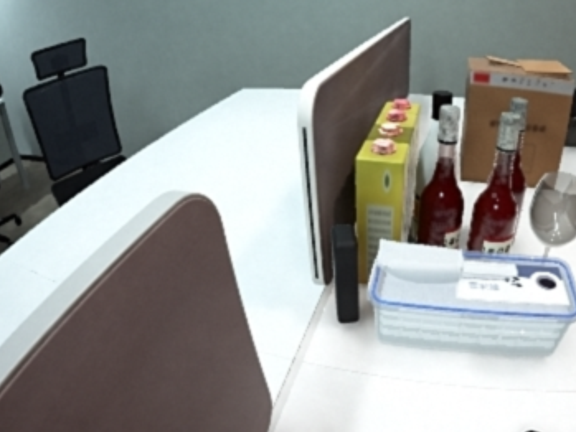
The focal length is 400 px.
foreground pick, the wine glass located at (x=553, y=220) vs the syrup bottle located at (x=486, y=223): The wine glass.
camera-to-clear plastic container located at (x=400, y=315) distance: 48.1 centimetres.
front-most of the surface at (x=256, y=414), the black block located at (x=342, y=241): The surface at (x=256, y=414).
